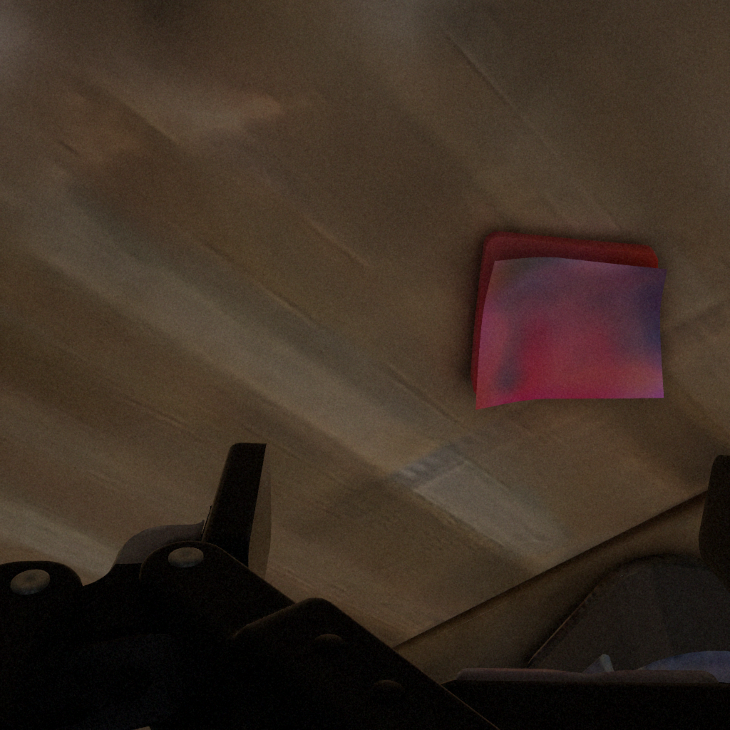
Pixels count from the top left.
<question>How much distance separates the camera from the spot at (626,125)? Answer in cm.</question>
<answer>I'd say 22.1 cm.</answer>
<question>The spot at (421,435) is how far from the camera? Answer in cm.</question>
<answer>I'd say 30.5 cm.</answer>
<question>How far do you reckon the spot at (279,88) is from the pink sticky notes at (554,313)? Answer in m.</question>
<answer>I'd say 0.111 m.</answer>
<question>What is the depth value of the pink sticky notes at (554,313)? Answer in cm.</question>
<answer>I'd say 25.9 cm.</answer>
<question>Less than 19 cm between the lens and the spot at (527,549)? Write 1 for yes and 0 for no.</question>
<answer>0</answer>
